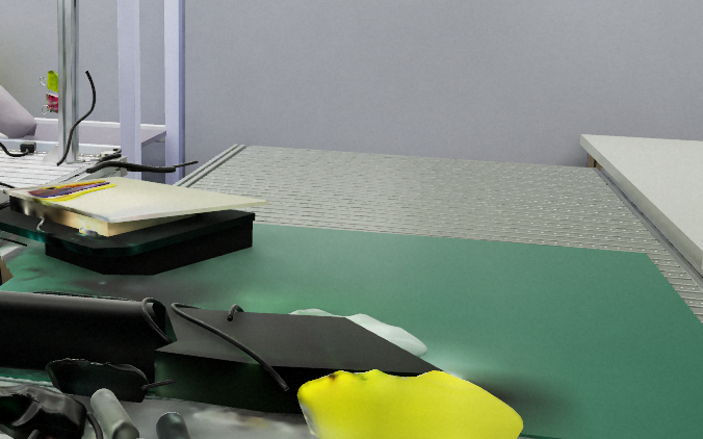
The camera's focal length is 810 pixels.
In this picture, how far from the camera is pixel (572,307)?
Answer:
The photo places pixel (572,307) at a depth of 1.063 metres.
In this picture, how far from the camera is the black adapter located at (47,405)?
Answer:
The photo places the black adapter located at (47,405) at a depth of 0.685 metres.
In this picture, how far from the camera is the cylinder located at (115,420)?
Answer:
The photo places the cylinder located at (115,420) at a depth of 0.659 metres.
